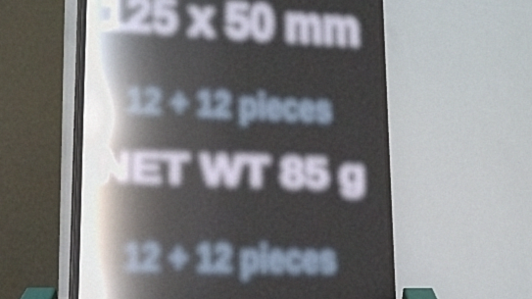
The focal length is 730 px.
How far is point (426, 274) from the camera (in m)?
0.168
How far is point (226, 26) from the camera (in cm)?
10.5
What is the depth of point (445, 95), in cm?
17.6
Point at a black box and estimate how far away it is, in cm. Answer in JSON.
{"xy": [211, 114], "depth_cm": 10.2}
